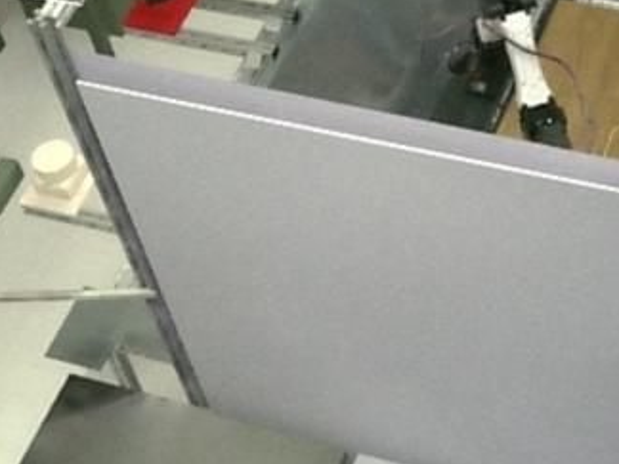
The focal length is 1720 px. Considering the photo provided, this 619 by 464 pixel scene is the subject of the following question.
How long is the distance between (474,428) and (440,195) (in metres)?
0.633

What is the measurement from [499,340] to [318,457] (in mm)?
626

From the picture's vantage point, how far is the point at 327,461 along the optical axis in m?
3.146

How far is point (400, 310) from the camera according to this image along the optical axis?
8.835 feet

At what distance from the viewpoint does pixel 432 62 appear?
3717mm

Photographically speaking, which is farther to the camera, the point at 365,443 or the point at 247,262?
the point at 365,443

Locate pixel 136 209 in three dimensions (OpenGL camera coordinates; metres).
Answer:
(-0.275, 0.036, -2.761)

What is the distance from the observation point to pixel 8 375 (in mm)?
4353

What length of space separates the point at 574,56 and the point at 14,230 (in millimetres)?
1719

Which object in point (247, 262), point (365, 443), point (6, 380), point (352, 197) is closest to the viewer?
point (352, 197)

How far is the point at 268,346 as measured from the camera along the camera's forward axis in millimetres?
2955

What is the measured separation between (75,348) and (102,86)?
99.1 cm

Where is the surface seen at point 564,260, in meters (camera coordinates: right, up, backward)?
(0.360, -0.040, -2.415)

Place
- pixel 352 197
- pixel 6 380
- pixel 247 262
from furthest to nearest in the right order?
pixel 6 380, pixel 247 262, pixel 352 197

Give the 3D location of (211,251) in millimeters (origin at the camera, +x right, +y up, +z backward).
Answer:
(-158, -31, -2775)

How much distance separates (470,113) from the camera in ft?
11.820

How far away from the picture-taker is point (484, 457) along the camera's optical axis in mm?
2970

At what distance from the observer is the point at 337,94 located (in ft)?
12.154

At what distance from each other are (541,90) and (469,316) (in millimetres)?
763

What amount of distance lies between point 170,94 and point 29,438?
6.095 ft

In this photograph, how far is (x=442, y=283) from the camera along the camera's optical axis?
2585 mm

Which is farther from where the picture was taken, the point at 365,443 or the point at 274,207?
the point at 365,443
